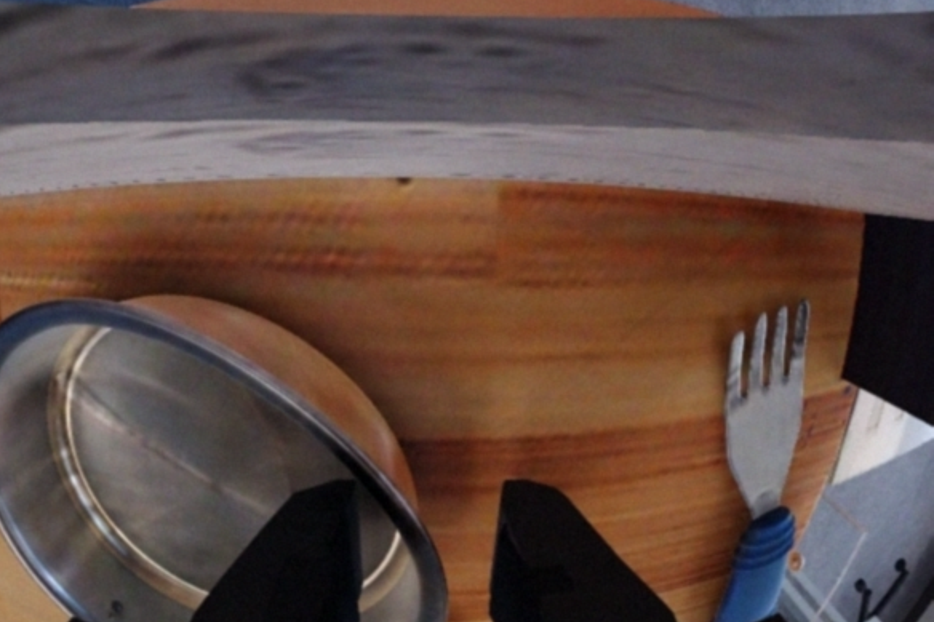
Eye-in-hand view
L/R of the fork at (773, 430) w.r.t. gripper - Right
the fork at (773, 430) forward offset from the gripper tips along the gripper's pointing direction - 0.012 metres
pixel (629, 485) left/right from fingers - Right 0.046 metres
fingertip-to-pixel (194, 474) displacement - Left 0.052 metres, up 0.002 metres, forward 0.013 metres
